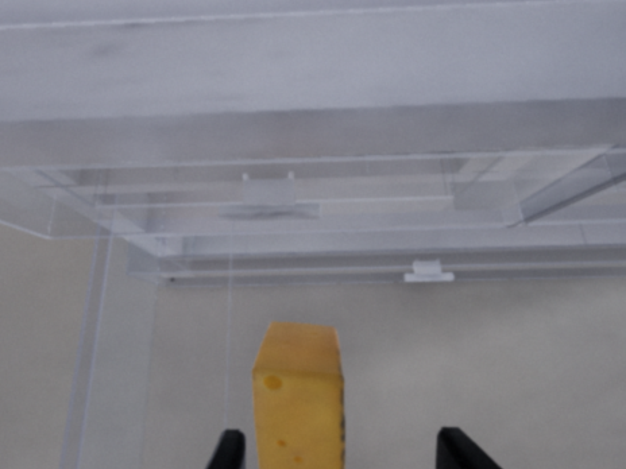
The gap between the jaw tips and the surface at (33, 435) is about 0.24 m.
The gap between the jaw tips and the yellow wedge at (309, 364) is about 0.04 m.
